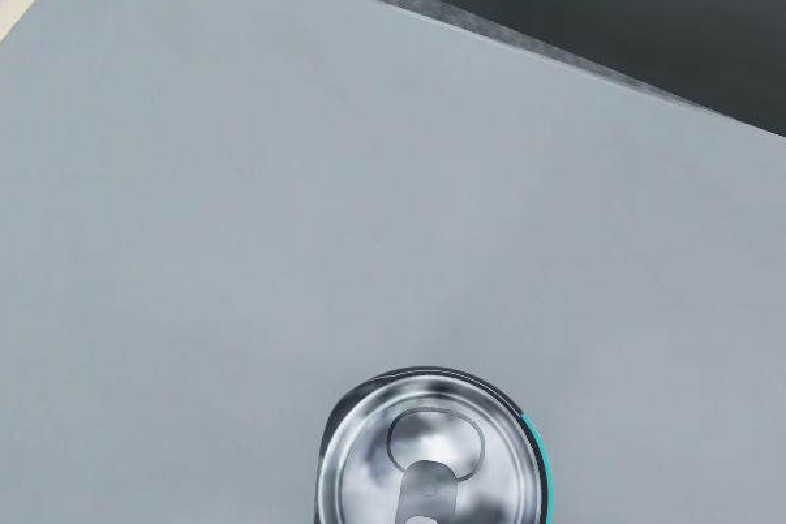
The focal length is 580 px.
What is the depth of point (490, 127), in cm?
30.8
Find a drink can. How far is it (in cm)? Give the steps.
Location: (396, 509)
Edges: (314, 499), (552, 499)
Apparent size = 552 - 314 = 238 px
Real size ≈ 5.9 cm
Distance = focal length * real size / apparent size = 580 * 5.9 / 238 = 14.4 cm
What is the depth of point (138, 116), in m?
0.314
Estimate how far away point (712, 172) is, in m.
0.297
